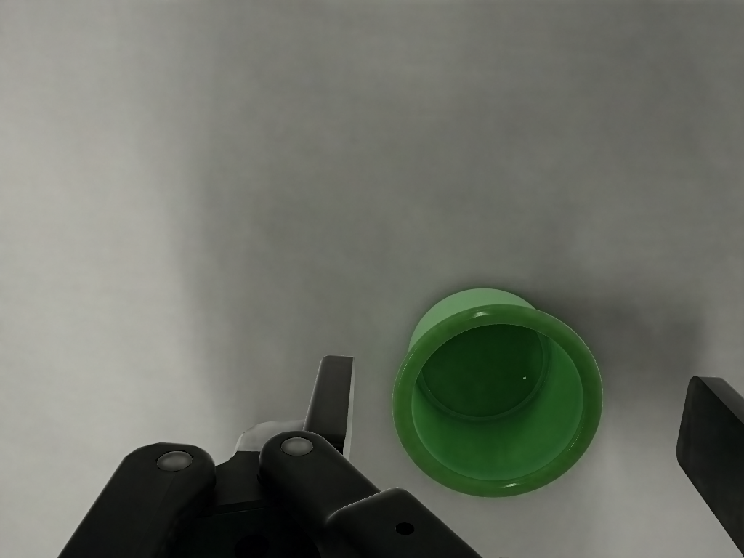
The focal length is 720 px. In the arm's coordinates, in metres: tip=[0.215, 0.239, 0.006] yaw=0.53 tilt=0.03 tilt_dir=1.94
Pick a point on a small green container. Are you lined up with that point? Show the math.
Small green container: pixel (476, 426)
Spot straight below the gripper: (482, 321)
Error right in the image ≈ 0.001 m
Error up in the image ≈ -0.033 m
Image right, in the arm's axes = (cos(yaw), sin(yaw)) = (cos(0.53), sin(0.53)) = (0.863, 0.506)
Image up, in the arm's axes = (-sin(yaw), cos(yaw)) = (-0.506, 0.863)
Move = error right · image right + error up · image up = 0.001 · (0.863, 0.506) + (-0.033) · (-0.506, 0.863) = (0.018, -0.028) m
Target = tip + move = (0.215, 0.239) + (0.018, -0.028) = (0.233, 0.211) m
Distance to move = √(0.018² + (-0.028)²) = 0.033 m
Lined up (within 0.02 m)? 0.033 ≥ 0.02, so no
